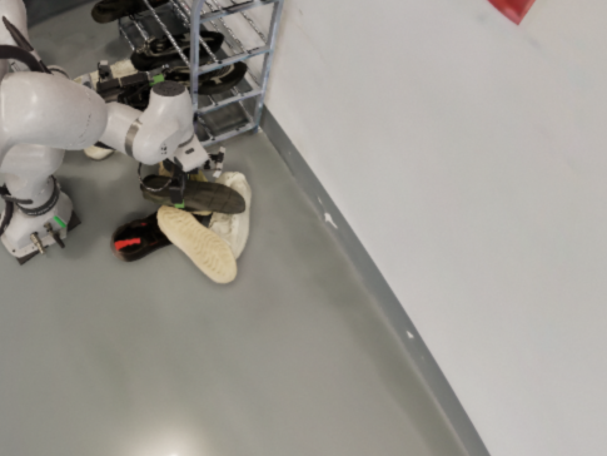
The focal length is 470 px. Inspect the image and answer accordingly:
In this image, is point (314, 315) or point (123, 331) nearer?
point (123, 331)

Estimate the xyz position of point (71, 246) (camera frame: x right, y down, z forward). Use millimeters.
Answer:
(-604, 47, 1131)

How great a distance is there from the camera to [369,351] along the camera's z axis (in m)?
1.19

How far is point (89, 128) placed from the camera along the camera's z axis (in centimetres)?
66.0

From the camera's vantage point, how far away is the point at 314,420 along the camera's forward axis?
109.2 centimetres

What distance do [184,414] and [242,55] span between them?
2.793 ft

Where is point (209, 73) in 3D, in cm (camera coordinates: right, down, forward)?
(-23.4, -39.9, 115.4)

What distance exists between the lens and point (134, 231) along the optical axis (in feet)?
3.71

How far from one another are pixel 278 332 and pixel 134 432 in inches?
17.00

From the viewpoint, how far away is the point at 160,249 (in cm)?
118.1

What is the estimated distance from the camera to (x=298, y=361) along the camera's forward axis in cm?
114.3

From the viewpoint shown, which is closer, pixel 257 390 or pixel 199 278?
pixel 257 390

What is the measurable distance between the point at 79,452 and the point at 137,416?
171mm

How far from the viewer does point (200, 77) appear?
3.737 feet

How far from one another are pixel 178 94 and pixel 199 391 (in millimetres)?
680

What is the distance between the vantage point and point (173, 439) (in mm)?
1001

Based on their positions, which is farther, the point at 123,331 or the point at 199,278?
the point at 199,278
